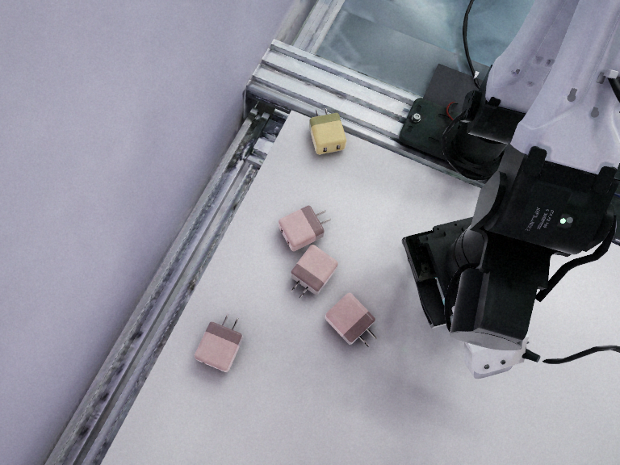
Prompt: In this image, which is closer: the yellow plug block @ (x=324, y=134) or the pink plug block @ (x=214, y=343)?
Response: The pink plug block

Prompt: Which one is deeper in the image, point (x=430, y=360) or point (x=24, y=274)?
Response: Point (x=430, y=360)

Prompt: What depth would a depth sensor at the camera report for point (x=429, y=299)?
Response: ~55.1 cm

Prompt: farther from camera: point (x=335, y=148) than point (x=574, y=71)? Write 1 for yes and 0 for no.
Response: 1

Prompt: Camera distance of point (x=65, y=63)?
Response: ~37.3 cm

Prompt: Depth to point (x=574, y=299), please.
Response: ~65.4 cm

Prompt: Distance of point (x=24, y=274) relative to the pink plug block @ (x=214, y=343)?
Response: ~22.7 cm

